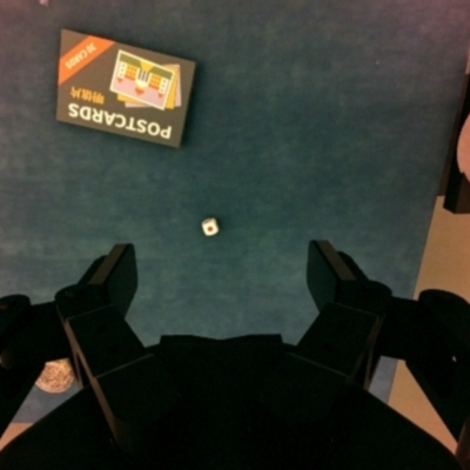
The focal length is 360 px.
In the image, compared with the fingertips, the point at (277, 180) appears higher.
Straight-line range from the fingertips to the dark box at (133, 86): 12.3 in.
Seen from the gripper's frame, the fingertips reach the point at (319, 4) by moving 4.0 in right, 6.0 in up and 11.8 in forward.
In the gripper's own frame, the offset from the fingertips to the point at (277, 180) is 2.8 in right, 1.4 in down and 11.9 in forward.
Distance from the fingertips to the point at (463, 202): 15.9 in.
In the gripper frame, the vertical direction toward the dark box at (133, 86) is up.
